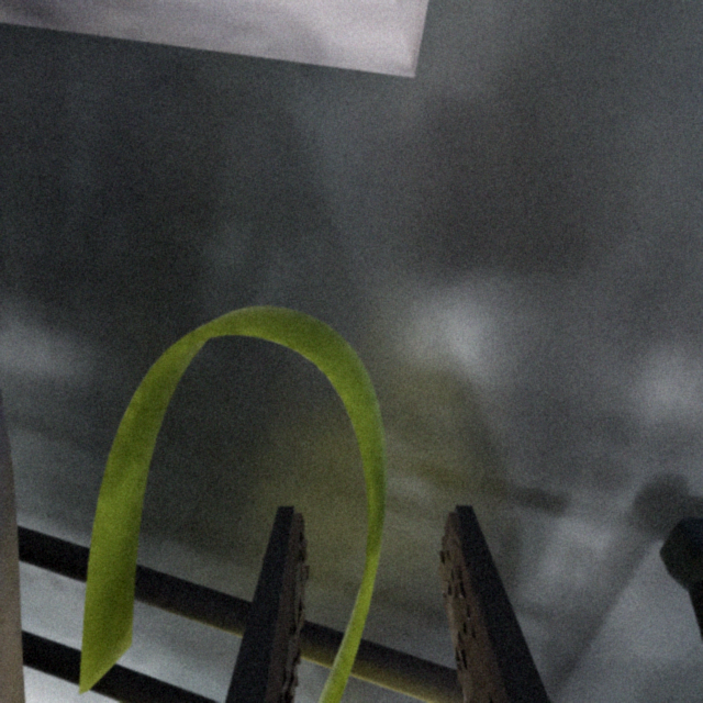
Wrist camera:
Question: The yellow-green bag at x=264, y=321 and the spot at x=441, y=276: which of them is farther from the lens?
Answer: Probably the spot at x=441, y=276.

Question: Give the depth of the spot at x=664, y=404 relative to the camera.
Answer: Its depth is about 9.3 inches.

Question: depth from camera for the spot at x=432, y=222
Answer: I'd say 8.9 inches.

